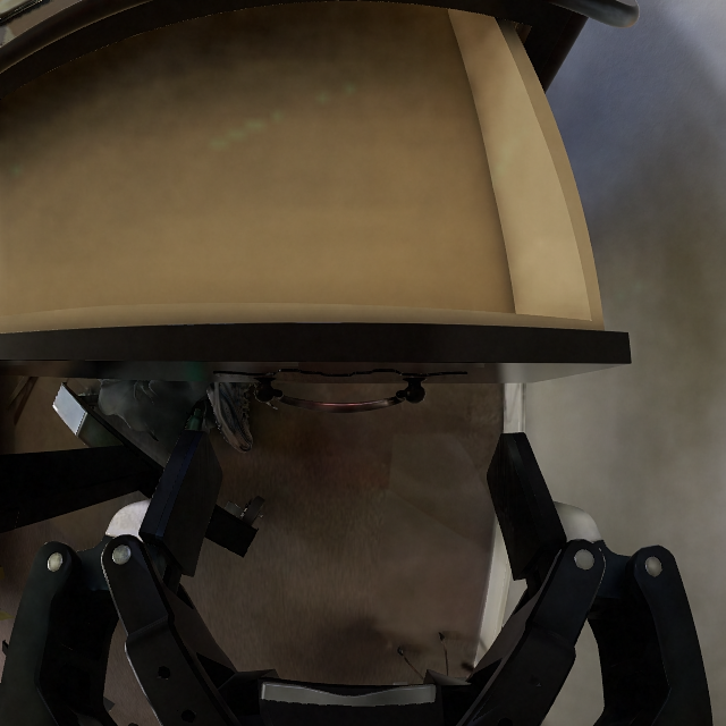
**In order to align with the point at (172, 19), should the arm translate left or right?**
left

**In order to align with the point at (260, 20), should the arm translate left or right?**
left

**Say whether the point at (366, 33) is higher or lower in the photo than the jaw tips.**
higher

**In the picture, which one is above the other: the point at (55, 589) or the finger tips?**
the finger tips

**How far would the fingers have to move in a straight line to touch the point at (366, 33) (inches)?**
12.2 in

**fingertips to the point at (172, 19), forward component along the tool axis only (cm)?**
13.5 cm

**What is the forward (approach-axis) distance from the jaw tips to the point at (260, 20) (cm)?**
27.2 cm

